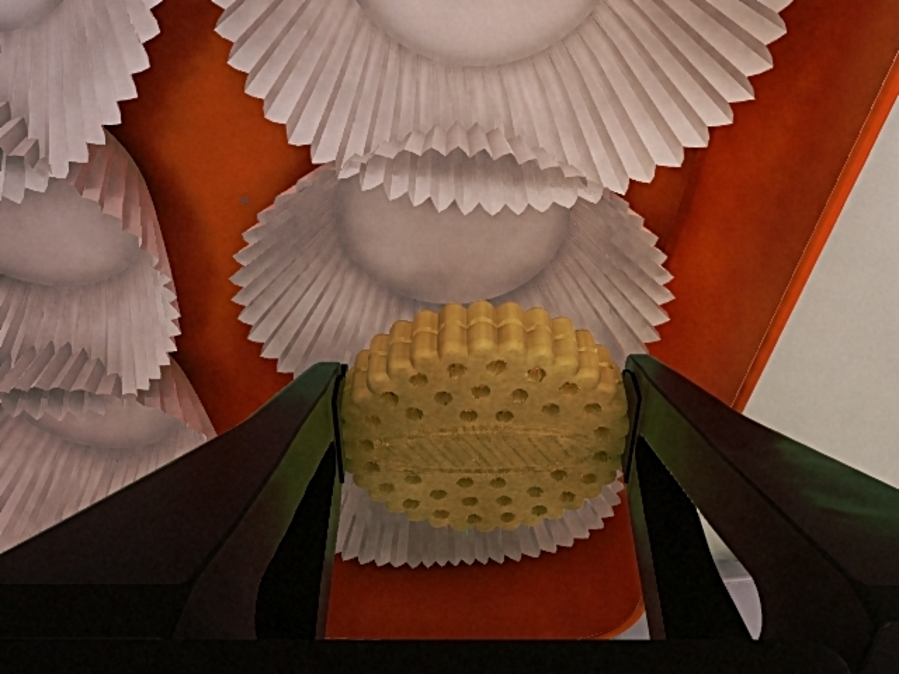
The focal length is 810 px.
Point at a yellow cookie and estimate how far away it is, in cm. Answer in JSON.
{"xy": [517, 428], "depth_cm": 13.1}
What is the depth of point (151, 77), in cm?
15.2
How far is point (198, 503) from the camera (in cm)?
7.9
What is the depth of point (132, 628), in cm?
6.0
